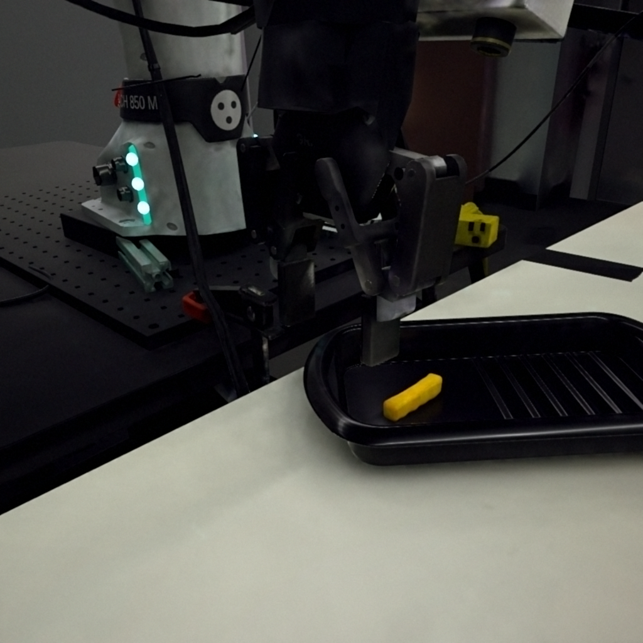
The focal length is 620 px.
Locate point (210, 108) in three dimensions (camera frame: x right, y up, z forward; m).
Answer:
(-0.101, 0.193, 0.559)

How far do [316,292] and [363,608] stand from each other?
0.333 m

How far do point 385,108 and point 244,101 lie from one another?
35.9 cm

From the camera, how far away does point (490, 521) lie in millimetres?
312

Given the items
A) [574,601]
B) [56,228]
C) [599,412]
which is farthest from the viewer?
[56,228]

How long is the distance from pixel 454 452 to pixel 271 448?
0.109 meters

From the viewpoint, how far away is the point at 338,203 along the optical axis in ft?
0.936

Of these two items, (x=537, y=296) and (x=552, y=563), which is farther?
(x=537, y=296)

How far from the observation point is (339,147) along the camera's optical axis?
0.284 meters

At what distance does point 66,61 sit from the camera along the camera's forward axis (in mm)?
1914

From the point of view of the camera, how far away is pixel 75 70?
193.8cm

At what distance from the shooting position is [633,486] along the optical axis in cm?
33.1

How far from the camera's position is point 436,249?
27.0 cm

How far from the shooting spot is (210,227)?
23.22 inches

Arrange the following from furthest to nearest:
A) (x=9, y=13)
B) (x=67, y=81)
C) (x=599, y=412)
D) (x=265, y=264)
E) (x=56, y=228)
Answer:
(x=67, y=81) → (x=9, y=13) → (x=56, y=228) → (x=265, y=264) → (x=599, y=412)

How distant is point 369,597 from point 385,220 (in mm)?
171

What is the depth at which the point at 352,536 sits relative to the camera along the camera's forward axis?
30.6 centimetres

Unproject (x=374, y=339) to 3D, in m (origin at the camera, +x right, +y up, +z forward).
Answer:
(0.026, -0.009, 0.304)

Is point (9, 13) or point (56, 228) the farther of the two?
point (9, 13)

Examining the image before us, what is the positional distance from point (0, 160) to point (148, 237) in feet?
2.812

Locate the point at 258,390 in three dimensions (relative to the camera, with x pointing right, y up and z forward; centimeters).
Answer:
(-4.5, -4.9, 43.9)

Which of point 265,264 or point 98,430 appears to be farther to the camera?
point 265,264

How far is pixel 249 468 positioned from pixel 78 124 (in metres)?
1.933
